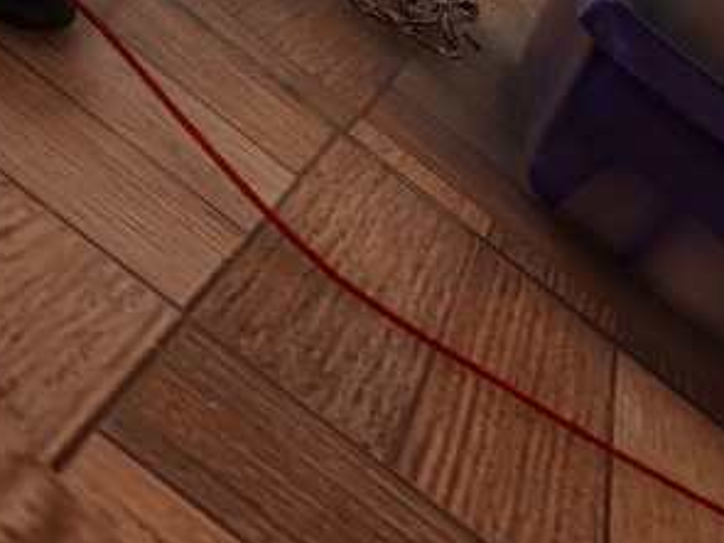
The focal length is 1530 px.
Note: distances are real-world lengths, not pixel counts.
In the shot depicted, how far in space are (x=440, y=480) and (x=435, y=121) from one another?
0.218 metres

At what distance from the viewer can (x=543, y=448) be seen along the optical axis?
34.1 cm

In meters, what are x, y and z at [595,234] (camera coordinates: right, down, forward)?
(0.075, -0.012, 0.491)

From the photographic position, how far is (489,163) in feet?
1.631

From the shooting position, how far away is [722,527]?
0.372m

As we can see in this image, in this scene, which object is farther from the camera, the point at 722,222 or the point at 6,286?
the point at 722,222

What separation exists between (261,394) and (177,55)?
0.461 feet

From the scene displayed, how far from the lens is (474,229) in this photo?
0.433 m

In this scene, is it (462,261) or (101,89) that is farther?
(462,261)

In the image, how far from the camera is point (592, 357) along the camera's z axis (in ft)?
1.344

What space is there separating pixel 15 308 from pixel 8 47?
98 mm

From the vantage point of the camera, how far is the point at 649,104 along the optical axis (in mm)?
468

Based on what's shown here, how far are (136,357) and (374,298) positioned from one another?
9.6 cm

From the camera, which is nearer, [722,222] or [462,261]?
[462,261]

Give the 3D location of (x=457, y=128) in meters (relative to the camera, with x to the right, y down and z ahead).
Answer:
(0.032, -0.047, 0.506)

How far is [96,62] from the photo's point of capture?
1.160 feet

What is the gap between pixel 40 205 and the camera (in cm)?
28.2

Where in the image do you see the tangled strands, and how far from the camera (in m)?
(384, 13), 0.540 m
